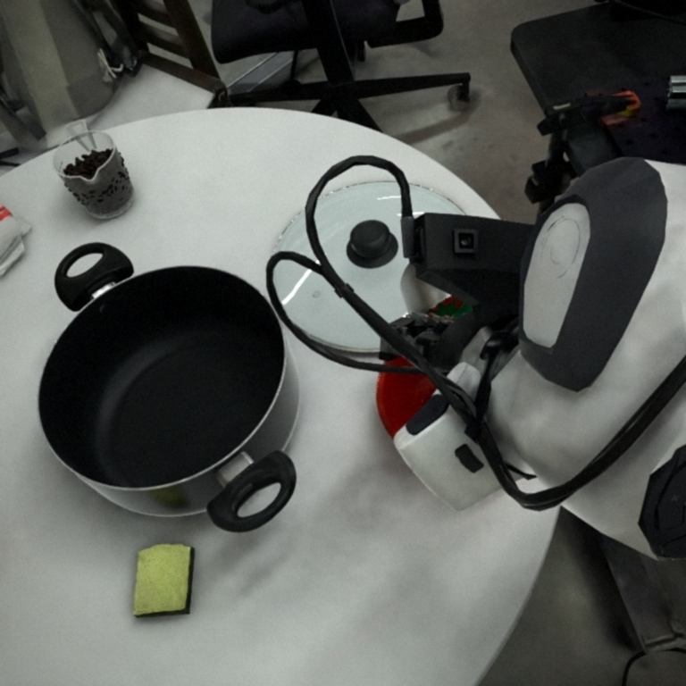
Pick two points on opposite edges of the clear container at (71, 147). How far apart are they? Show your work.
True span ≈ 7.8 cm
Endpoints: (69, 188), (117, 150)
Span in the image = √((117 − 69)² + (188 − 150)²) = 61 px
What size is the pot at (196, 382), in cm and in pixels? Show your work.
True span ≈ 25.7 cm
Endpoints: (44, 361), (297, 414)
Span in the image = √((297 − 44)² + (414 − 361)²) = 258 px
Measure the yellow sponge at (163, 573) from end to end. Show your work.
True span ≈ 6.3 cm
Endpoints: (161, 616), (166, 544)
Span in the image = √((166 − 161)² + (616 − 544)²) = 72 px
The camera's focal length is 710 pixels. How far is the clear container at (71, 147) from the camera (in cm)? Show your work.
Distance from the camera = focal length × true span ÷ span in the image = 710 × 7.8 ÷ 61 = 90.8 cm
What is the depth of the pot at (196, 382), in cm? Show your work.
Distance from the camera = focal length × true span ÷ span in the image = 710 × 25.7 ÷ 258 = 70.7 cm
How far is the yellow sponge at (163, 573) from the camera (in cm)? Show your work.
Distance from the camera = focal length × true span ÷ span in the image = 710 × 6.3 ÷ 72 = 62.1 cm
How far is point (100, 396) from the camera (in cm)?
77.6
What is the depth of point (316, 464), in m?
0.713
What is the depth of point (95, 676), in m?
0.636
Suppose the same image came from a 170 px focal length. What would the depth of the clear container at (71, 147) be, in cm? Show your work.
Distance from the camera = focal length × true span ÷ span in the image = 170 × 7.8 ÷ 61 = 21.7 cm
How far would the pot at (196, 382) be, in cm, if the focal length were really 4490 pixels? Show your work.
Distance from the camera = focal length × true span ÷ span in the image = 4490 × 25.7 ÷ 258 = 447.3 cm
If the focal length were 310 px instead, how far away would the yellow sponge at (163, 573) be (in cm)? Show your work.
Distance from the camera = focal length × true span ÷ span in the image = 310 × 6.3 ÷ 72 = 27.1 cm
